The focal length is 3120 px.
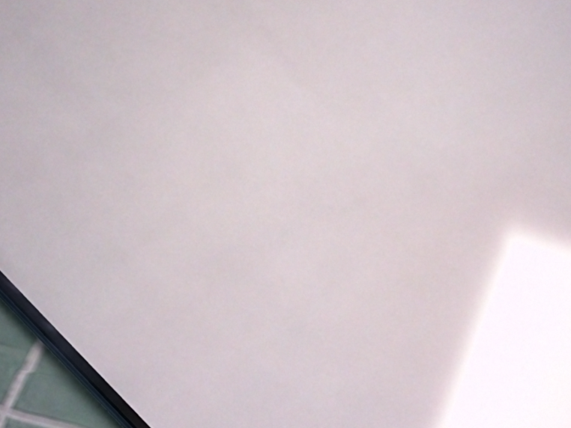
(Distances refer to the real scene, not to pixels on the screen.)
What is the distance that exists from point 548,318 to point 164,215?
107mm

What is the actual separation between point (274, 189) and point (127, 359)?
7.1 centimetres

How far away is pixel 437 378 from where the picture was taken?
31.84 inches

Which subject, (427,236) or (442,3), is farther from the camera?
(442,3)

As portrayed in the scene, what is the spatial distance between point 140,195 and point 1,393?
0.240ft

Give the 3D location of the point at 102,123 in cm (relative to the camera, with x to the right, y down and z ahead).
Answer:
(-5.1, -2.5, 86.3)

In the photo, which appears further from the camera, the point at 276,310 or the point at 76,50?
the point at 76,50

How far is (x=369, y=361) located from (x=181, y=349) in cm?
4.9

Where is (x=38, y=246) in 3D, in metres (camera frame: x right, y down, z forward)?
(-0.066, 0.009, 0.833)

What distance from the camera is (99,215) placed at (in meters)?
0.841

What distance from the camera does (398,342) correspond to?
81.6 cm

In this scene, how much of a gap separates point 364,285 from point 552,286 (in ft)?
0.165

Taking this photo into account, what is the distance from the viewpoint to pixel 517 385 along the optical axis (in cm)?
80.8

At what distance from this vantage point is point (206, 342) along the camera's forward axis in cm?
81.4

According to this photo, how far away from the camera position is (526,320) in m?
0.822

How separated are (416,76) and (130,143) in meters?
0.084

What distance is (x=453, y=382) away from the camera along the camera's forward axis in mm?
808

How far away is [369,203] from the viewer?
84.7cm

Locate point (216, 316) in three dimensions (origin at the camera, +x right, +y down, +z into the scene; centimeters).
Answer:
(-1.8, 2.7, 82.0)

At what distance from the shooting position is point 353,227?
0.841 metres
